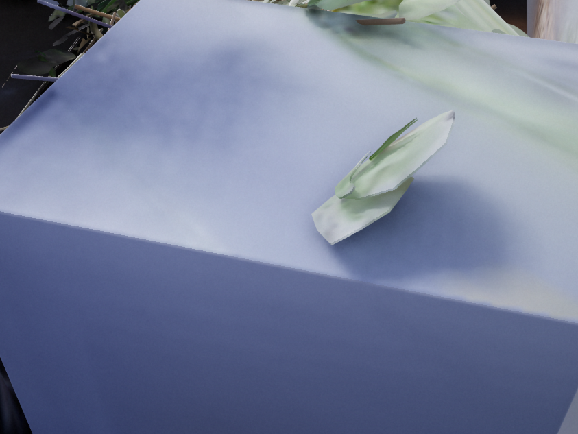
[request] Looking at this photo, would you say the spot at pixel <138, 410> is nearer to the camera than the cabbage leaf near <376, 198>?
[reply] No
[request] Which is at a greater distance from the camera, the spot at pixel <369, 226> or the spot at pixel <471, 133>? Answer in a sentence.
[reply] That would be the spot at pixel <471, 133>.
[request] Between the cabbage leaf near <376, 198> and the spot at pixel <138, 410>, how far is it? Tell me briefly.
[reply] roughly 16.5 centimeters
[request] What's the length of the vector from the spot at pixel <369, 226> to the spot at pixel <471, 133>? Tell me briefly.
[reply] ~7.5 centimeters
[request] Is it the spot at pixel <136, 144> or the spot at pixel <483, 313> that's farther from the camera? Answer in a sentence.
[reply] The spot at pixel <136, 144> is further away.
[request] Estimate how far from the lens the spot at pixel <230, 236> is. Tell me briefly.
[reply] Looks like 26.3 centimeters.
